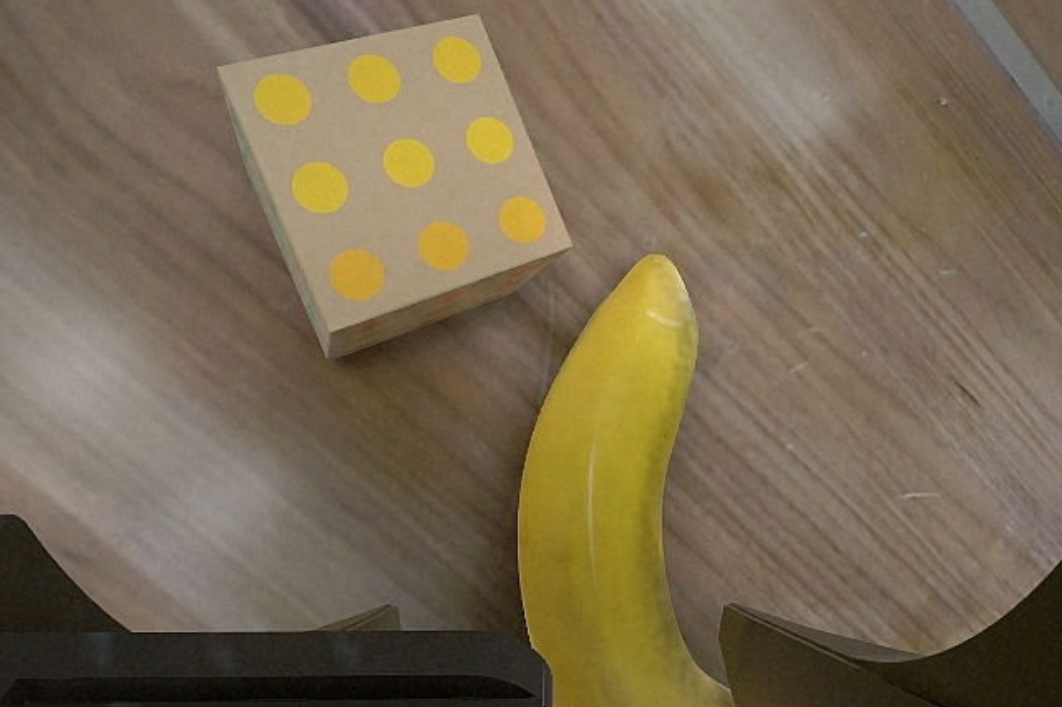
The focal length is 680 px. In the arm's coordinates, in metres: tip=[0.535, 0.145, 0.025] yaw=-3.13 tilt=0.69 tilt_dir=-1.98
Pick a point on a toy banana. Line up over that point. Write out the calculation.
Toy banana: pixel (589, 528)
Spot straight below the gripper: (534, 597)
Offset right in the picture ≈ 0.010 m
Offset up in the picture ≈ 0.019 m
Picture right, in the arm's axes = (cos(yaw), sin(yaw)) = (cos(-3.13), sin(-3.13)) = (-1.000, -0.012)
Picture up, in the arm's axes = (-sin(yaw), cos(yaw)) = (0.012, -1.000)
Move = offset right * picture right + offset up * picture up = 0.010 * (-1.000, -0.012) + 0.019 * (0.012, -1.000) = (-0.010, -0.019) m
New position = tip + move = (0.535, 0.145) + (-0.010, -0.019) = (0.525, 0.126) m
Distance to move = sqrt((-0.010)^2 + (-0.019)^2) = 0.021 m
Lined up before moving (within 0.02 m)? 0.021 >= 0.02, so no
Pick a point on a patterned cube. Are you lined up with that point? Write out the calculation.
Patterned cube: pixel (455, 216)
Spot straight below the gripper: (534, 597)
Offset right in the picture ≈ -0.029 m
Offset up in the picture ≈ 0.088 m
Picture right, in the arm's axes = (cos(yaw), sin(yaw)) = (cos(-3.13), sin(-3.13)) = (-1.000, -0.012)
Picture up, in the arm's axes = (-sin(yaw), cos(yaw)) = (0.012, -1.000)
Move = offset right * picture right + offset up * picture up = -0.029 * (-1.000, -0.012) + 0.088 * (0.012, -1.000) = (0.030, -0.088) m
New position = tip + move = (0.535, 0.145) + (0.030, -0.088) = (0.565, 0.057) m
Distance to move = sqrt(0.030^2 + (-0.088)^2) = 0.093 m
Lined up (within 0.02 m)? 0.093 >= 0.02, so no
